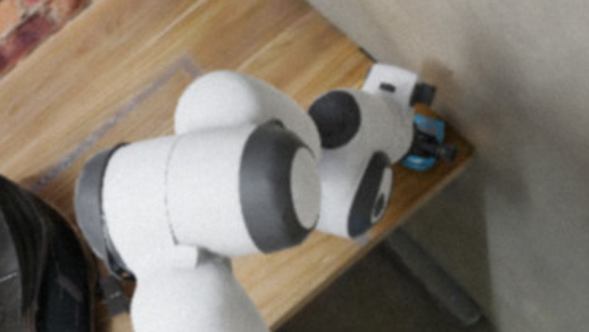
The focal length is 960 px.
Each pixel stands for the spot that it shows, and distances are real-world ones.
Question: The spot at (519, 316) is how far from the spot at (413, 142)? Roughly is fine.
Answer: 0.8 metres.

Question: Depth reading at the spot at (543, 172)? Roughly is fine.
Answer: 1.3 metres.

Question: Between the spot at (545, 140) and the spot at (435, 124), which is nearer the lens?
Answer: The spot at (545, 140).

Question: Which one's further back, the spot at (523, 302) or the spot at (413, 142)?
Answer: The spot at (523, 302).

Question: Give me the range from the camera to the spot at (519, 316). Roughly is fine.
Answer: 1.9 metres.

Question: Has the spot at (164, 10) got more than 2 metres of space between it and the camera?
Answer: No.

